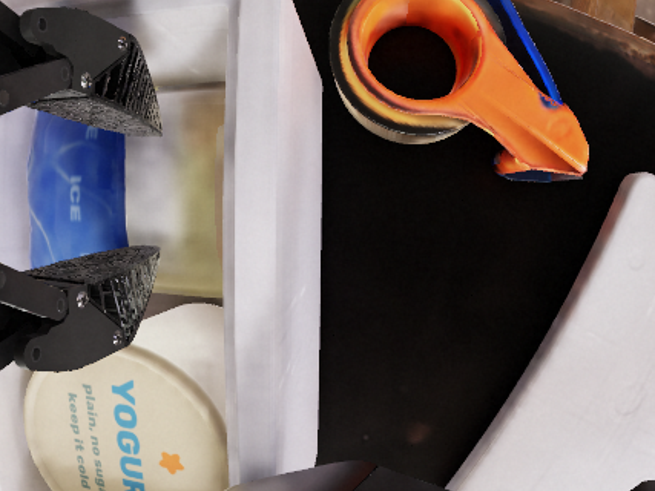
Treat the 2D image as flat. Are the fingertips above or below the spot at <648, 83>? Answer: below
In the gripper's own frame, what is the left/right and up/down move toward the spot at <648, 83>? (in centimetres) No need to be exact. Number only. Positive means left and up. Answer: -30, 8
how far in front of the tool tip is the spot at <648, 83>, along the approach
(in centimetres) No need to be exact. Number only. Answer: 15
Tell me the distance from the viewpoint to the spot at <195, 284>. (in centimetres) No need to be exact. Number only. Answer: 25
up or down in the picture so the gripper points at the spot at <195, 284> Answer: down
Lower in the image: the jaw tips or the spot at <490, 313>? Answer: the spot at <490, 313>
